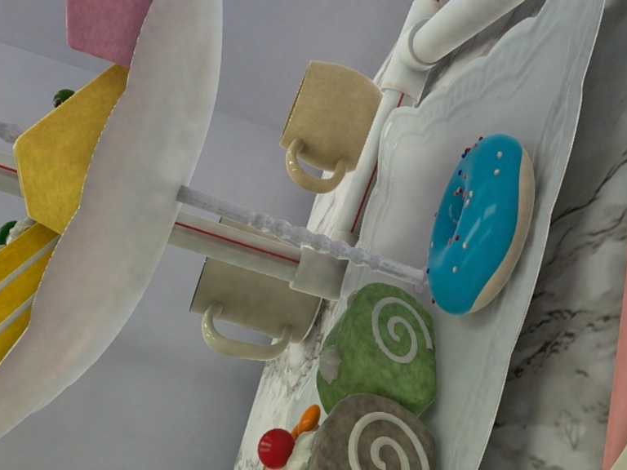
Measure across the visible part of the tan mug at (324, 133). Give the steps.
Actual size ≈ 12.3 cm
Edges: (304, 189), (349, 67)
Apparent size = √((349 - 304)² + (189 - 67)²) = 130 px
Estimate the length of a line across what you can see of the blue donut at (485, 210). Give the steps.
Actual size ≈ 6.5 cm
Edges: (451, 314), (510, 134)
Apparent size = √((510 - 451)² + (314 - 134)²) = 189 px
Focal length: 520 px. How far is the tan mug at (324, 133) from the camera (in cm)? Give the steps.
Distance from the camera = focal length · actual size / apparent size = 520 · 12.3 / 130 = 49.2 cm
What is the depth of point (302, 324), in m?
0.484
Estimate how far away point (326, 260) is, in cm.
38.6
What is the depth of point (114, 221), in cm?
16.1
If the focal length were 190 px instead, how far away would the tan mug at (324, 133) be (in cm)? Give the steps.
Distance from the camera = focal length · actual size / apparent size = 190 · 12.3 / 130 = 18.0 cm
